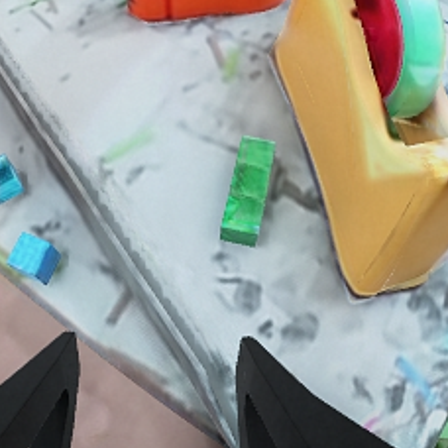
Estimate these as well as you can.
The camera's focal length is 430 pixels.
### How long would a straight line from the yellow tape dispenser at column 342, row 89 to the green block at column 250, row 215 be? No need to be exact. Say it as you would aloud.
eight centimetres

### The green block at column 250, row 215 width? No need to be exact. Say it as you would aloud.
two centimetres

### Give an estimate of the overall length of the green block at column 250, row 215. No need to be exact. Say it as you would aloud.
six centimetres

